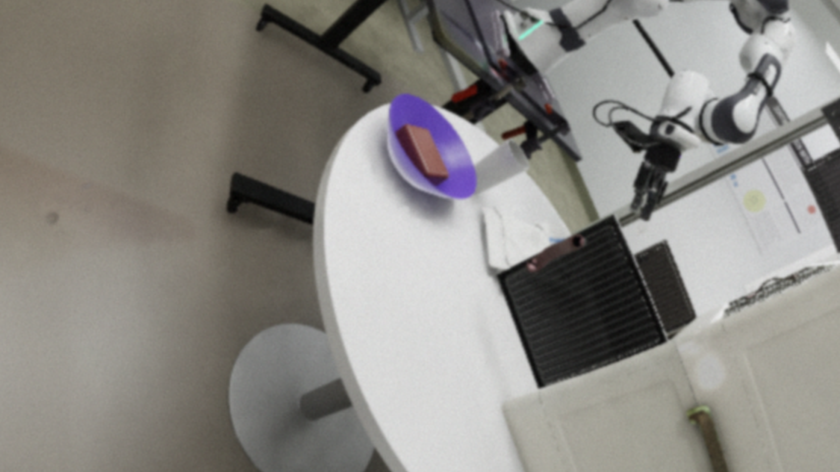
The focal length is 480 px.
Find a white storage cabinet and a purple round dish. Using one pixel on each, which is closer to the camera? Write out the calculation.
White storage cabinet: pixel (631, 383), depth ≈ 57.2 cm
Purple round dish: pixel (412, 105), depth ≈ 75.1 cm
Depths: 57.2 < 75.1
Closer: white storage cabinet
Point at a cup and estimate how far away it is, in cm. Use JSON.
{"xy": [506, 158], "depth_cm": 81.9}
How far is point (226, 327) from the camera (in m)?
1.143
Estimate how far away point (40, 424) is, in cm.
66.0
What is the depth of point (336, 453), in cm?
124.7
